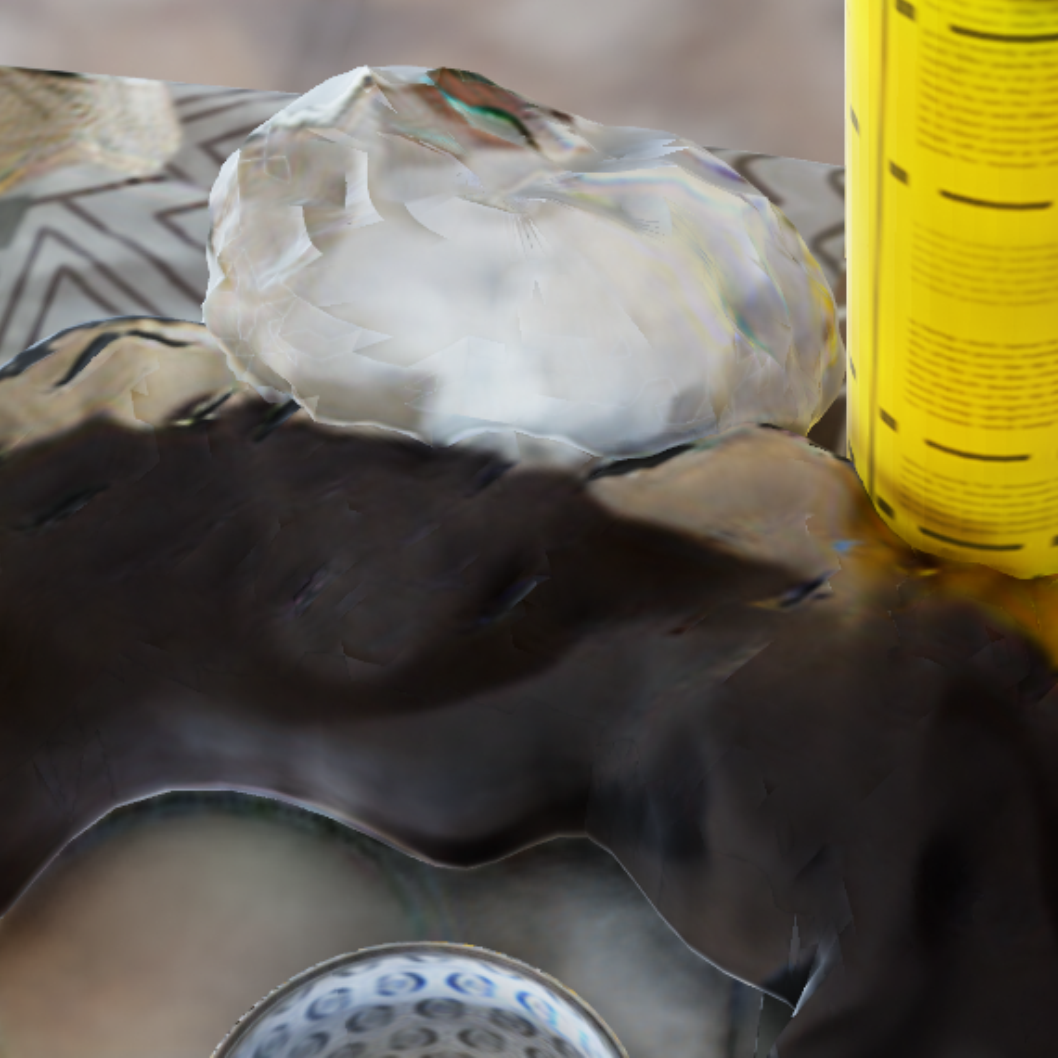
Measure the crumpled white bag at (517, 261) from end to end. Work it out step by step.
Real size ≈ 12.9 cm
Edge pixels: (208, 240), (829, 284)
Apparent size = sqrt((829 - 208)^2 + (284 - 240)^2) = 623 px
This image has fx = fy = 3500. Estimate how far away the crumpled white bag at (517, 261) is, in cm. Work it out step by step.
Depth = focal length * real size / apparent size = 3500 * 12.9 / 623 = 72.5 cm
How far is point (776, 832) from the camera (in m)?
0.647
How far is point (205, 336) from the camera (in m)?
0.728
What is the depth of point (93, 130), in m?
0.832
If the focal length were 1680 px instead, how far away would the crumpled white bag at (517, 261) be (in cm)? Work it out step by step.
Depth = focal length * real size / apparent size = 1680 * 12.9 / 623 = 34.8 cm
